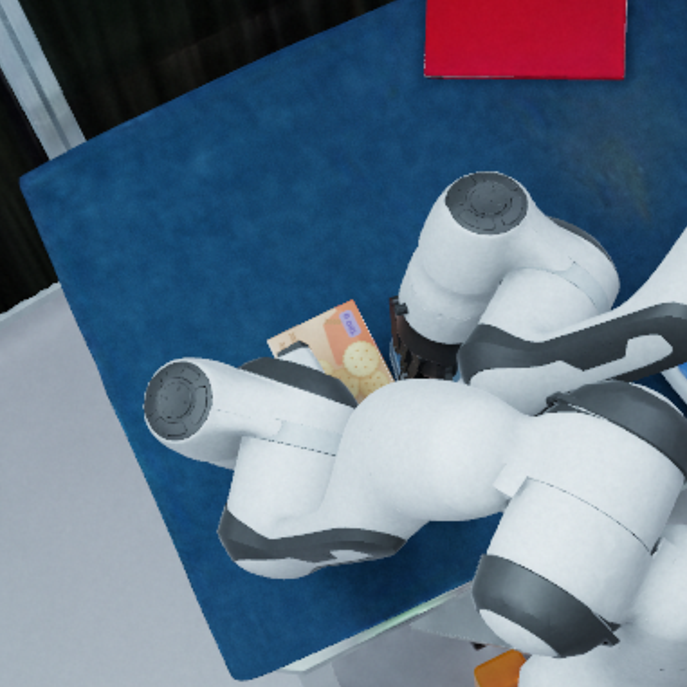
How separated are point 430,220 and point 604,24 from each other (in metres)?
0.565

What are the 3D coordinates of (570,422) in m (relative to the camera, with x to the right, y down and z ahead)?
(0.170, 0.059, 2.095)

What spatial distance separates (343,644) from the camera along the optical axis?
108.89 inches

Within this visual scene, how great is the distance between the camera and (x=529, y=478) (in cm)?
209.7

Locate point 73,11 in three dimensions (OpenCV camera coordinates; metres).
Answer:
(-0.281, -0.345, 2.915)

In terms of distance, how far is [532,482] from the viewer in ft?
6.852

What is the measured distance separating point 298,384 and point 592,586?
0.428 meters

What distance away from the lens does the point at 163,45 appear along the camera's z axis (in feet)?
10.154

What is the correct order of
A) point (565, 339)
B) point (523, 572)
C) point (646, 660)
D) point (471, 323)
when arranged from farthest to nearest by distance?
1. point (471, 323)
2. point (565, 339)
3. point (646, 660)
4. point (523, 572)

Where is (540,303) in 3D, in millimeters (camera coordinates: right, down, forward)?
(169, -34, 2409)

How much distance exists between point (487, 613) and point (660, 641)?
145mm

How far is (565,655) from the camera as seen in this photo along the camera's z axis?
2.081 metres

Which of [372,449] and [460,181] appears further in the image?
[460,181]

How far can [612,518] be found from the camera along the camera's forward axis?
2062 mm

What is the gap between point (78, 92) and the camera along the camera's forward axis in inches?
121.92

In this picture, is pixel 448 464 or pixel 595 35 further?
pixel 595 35

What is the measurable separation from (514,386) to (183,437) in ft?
0.938

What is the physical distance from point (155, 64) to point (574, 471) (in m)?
1.198

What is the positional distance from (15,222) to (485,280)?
1002mm

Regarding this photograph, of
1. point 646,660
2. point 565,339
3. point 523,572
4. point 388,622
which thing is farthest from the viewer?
point 388,622

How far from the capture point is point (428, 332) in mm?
2534

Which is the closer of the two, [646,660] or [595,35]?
[646,660]

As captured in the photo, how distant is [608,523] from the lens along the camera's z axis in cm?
205.9
